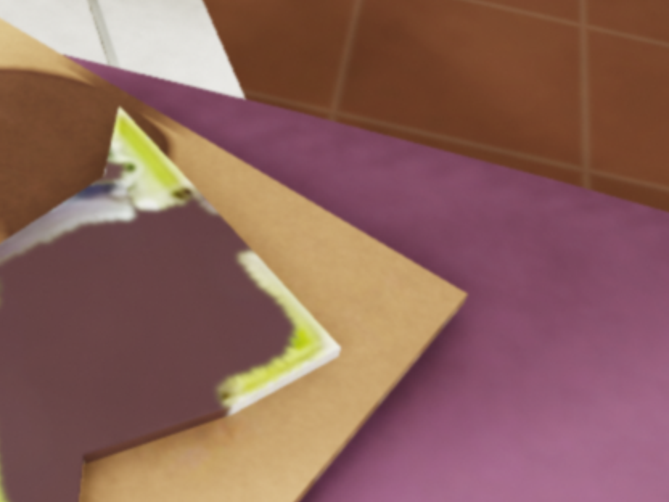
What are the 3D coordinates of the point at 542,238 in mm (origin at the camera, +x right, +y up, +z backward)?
(44, 2, -242)

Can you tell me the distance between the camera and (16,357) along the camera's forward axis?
18.4cm

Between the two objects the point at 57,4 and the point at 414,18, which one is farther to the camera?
the point at 414,18

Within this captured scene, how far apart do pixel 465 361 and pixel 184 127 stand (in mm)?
76

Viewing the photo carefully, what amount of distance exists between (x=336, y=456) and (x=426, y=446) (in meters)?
0.02

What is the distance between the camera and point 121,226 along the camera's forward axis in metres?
0.21

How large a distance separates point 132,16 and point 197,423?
630 millimetres

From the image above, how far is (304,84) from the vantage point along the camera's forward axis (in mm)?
1487

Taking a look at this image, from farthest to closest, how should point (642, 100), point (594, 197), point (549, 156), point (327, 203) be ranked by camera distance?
point (642, 100), point (549, 156), point (594, 197), point (327, 203)

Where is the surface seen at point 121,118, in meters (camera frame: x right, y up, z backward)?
(-0.044, 0.027, -0.230)

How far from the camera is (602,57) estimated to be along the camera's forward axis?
1.66 m

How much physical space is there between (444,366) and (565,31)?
5.062ft

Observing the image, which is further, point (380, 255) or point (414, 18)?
point (414, 18)

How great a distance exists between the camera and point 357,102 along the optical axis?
148.1 cm

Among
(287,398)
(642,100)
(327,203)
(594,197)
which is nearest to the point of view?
(287,398)

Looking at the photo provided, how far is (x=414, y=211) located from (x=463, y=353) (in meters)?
0.04

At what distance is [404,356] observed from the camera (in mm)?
205

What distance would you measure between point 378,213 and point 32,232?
7.3 centimetres

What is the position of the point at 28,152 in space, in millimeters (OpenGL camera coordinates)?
(-61, 20, -224)

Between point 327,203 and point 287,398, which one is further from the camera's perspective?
point 327,203

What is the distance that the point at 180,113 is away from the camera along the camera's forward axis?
0.25 metres

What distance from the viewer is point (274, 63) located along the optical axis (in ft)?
4.94

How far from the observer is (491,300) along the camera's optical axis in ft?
0.74
